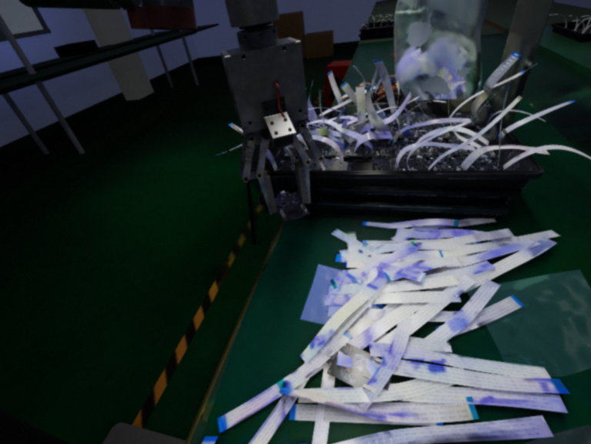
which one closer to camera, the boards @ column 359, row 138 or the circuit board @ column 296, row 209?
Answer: circuit board
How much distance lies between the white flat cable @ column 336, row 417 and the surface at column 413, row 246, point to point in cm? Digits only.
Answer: 25.9
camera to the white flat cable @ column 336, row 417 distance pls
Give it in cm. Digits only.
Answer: 29.0
